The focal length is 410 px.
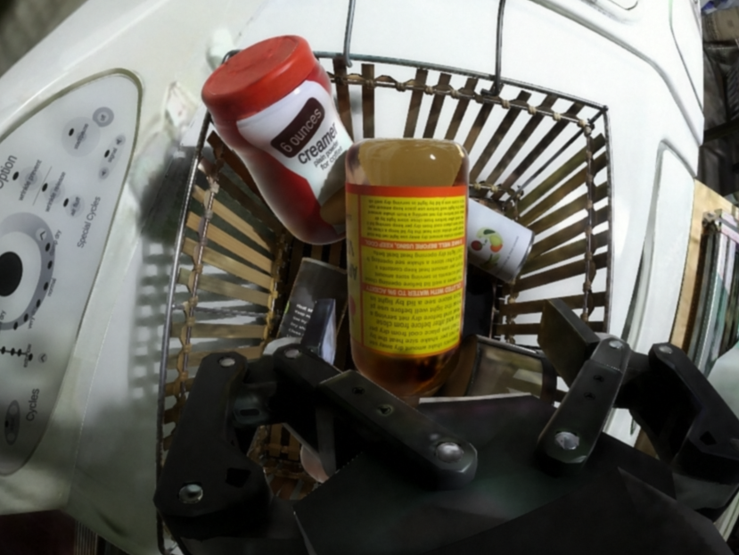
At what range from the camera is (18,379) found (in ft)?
0.757

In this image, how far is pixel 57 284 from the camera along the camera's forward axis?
9.91 inches

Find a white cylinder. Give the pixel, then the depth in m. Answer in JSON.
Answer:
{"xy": [512, 246], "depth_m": 0.255}

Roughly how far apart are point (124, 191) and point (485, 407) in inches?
12.43

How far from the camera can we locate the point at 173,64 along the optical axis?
0.282 metres

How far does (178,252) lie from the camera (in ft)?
0.687

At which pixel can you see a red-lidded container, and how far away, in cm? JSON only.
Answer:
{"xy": [316, 148], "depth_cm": 21.0}

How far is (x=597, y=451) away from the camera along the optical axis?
7.6 cm

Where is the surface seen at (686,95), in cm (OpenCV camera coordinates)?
(40.5, -23.1, 36.9)

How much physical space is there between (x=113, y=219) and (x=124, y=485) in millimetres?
238

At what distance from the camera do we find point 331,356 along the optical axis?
14.2 centimetres

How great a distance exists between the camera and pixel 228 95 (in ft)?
0.574

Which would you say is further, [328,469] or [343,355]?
[343,355]

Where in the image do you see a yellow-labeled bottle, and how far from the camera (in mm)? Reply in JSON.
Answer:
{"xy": [394, 203], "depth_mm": 198}

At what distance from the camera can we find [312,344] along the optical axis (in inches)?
4.82

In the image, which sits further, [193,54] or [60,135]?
[193,54]

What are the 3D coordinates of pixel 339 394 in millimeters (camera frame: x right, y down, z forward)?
(-7, 26, 88)

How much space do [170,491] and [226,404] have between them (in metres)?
0.029

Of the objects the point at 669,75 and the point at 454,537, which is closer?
the point at 454,537

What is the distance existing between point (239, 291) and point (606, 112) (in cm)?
27.1
